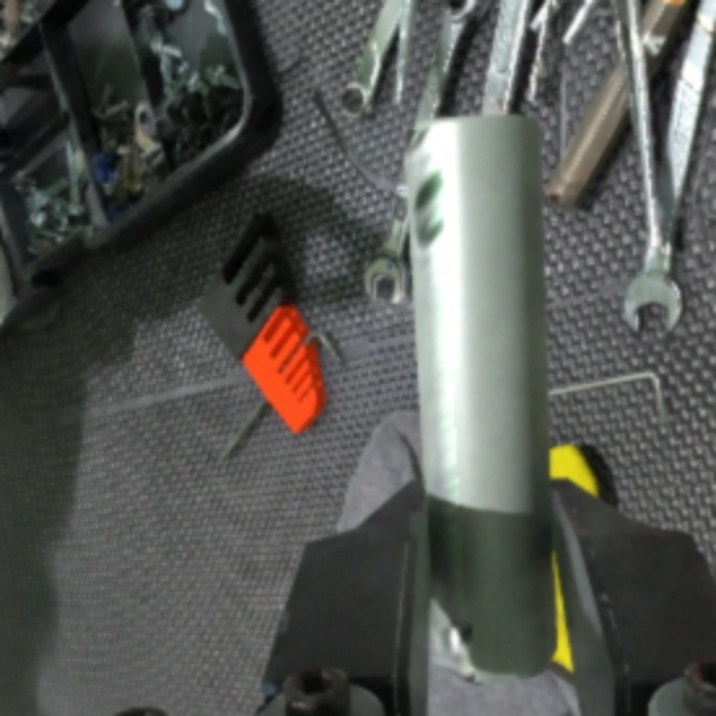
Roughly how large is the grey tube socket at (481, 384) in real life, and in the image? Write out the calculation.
Real size ≈ 7.2 cm
Edge pixels: (472, 117), (491, 681)
Apparent size = sqrt((491 - 472)^2 + (681 - 117)^2) = 564 px
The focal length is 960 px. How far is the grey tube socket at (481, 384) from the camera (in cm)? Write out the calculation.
Distance = focal length * real size / apparent size = 960 * 7.2 / 564 = 12.3 cm
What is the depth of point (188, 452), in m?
0.52
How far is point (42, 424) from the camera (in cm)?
61.2
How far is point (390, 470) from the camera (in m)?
0.42
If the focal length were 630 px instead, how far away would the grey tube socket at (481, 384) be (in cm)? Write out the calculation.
Distance = focal length * real size / apparent size = 630 * 7.2 / 564 = 8.0 cm
